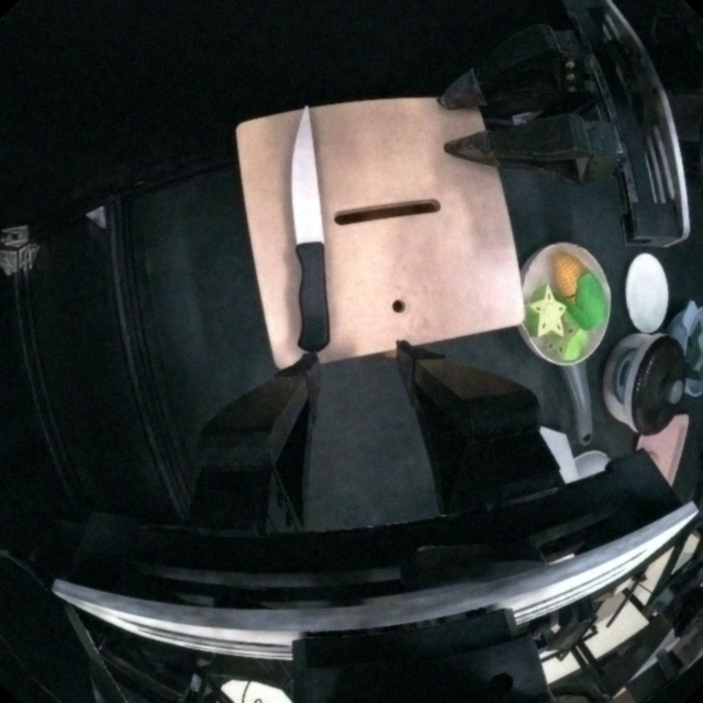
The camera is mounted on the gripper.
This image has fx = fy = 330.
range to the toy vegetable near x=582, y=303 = 25 centimetres
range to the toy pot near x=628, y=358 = 26 centimetres
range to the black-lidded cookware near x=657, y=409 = 25 centimetres
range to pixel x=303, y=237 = 16 centimetres
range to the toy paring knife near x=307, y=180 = 16 centimetres
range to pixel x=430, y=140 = 16 centimetres
